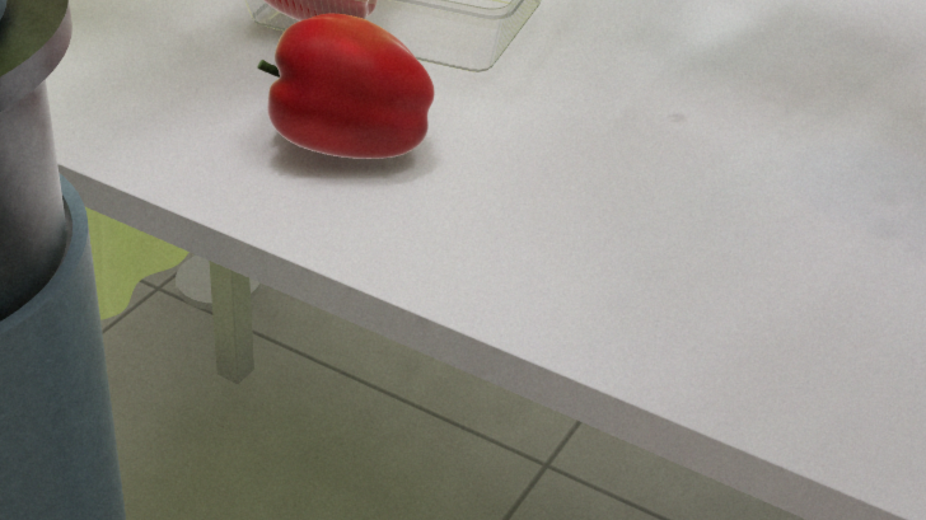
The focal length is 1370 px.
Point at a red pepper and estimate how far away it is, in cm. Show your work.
Position in the image: (388, 92)
Opposite edges: (258, 69), (432, 103)
Size in pixels = sqrt((432 - 258)^2 + (103 - 69)^2) = 177 px
Physical size: about 10.5 cm
Depth = focal length * physical size / size in pixels = 1370 * 10.5 / 177 = 81.3 cm
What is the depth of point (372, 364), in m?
1.762
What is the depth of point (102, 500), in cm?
67.2
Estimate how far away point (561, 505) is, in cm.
156.1
